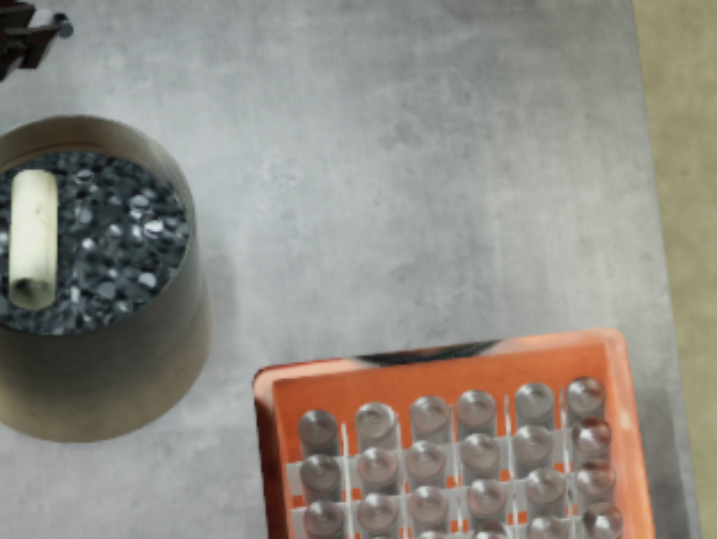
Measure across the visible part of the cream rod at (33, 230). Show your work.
Actual span ≈ 11.9 cm
Edges: (33, 169), (33, 309)
Span in the image = 309 - 169 = 140 px
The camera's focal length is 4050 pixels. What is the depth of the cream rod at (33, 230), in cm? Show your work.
Depth = focal length * actual span / span in the image = 4050 * 11.9 / 140 = 344.2 cm
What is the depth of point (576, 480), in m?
3.301
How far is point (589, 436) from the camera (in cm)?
331.6
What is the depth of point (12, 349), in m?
3.312
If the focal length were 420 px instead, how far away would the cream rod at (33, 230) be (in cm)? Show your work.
Depth = focal length * actual span / span in the image = 420 * 11.9 / 140 = 35.7 cm
